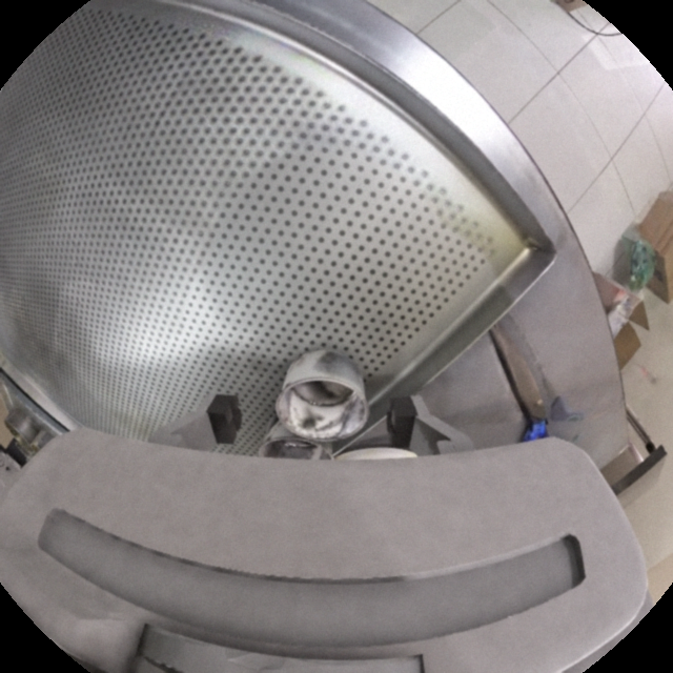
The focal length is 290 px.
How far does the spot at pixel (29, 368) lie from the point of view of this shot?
Approximately 16.2 cm.
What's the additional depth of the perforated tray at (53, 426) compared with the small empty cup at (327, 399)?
Something like 4.4 cm.
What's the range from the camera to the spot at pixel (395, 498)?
Depth: 6.4 cm.
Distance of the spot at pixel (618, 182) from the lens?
Roughly 72.1 cm.
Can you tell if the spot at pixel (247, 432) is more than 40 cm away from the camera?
No.
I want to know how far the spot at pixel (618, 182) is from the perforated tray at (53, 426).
Around 188.9 cm.
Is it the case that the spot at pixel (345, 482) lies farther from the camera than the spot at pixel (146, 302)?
No.
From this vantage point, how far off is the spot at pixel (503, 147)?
Estimated at 8.5 cm.
